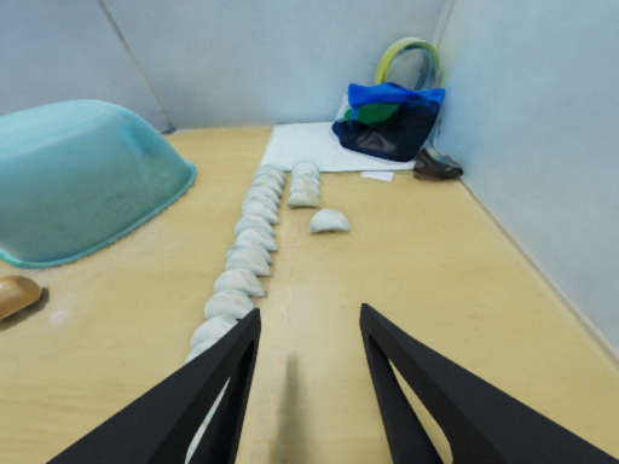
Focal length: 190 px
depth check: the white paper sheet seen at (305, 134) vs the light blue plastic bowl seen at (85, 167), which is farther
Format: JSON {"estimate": "white paper sheet"}
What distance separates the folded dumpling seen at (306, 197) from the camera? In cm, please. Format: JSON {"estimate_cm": 23.5}
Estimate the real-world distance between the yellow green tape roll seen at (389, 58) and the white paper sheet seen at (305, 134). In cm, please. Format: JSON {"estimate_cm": 16.9}
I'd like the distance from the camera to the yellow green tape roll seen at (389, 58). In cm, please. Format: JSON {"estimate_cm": 28.1}
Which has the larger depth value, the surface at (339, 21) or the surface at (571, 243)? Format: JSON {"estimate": "surface at (339, 21)"}
